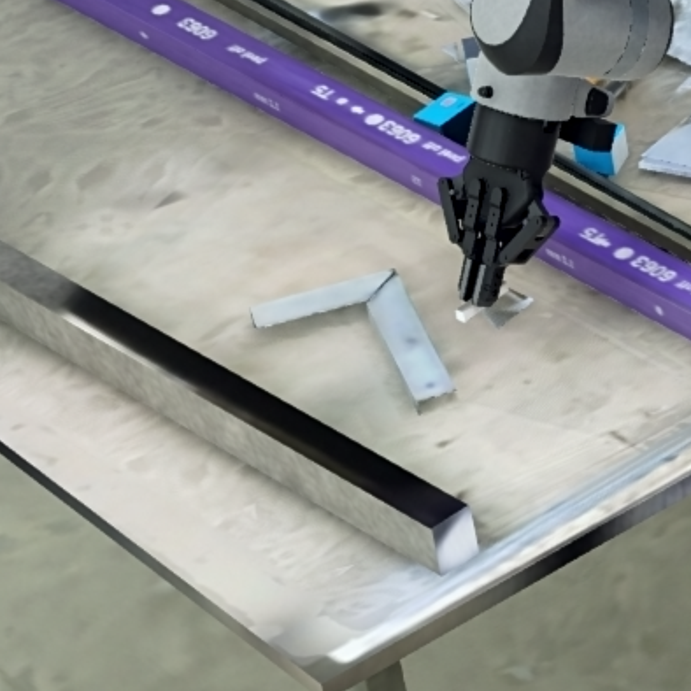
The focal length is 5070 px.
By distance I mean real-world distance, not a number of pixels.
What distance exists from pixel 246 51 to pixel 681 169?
49.2 centimetres

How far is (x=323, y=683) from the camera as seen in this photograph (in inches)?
159.35

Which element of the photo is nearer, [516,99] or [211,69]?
[516,99]

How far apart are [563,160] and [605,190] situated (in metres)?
0.066

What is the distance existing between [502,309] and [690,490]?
32.2 centimetres

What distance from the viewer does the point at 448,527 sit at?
412.1 centimetres

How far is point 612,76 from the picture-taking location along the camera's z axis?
4.226m

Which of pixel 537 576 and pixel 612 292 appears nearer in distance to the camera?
pixel 537 576

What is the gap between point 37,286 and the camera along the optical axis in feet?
14.815

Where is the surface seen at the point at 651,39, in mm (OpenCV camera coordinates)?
(254, -255, 4209)

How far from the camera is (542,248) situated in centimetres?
448.7

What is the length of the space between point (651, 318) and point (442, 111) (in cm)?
38.1

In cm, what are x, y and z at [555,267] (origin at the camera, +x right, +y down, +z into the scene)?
(18.6, -6.9, 448.5)

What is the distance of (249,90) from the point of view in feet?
15.739

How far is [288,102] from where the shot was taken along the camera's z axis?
4746 millimetres

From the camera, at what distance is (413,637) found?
4085mm

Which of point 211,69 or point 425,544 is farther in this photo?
point 211,69
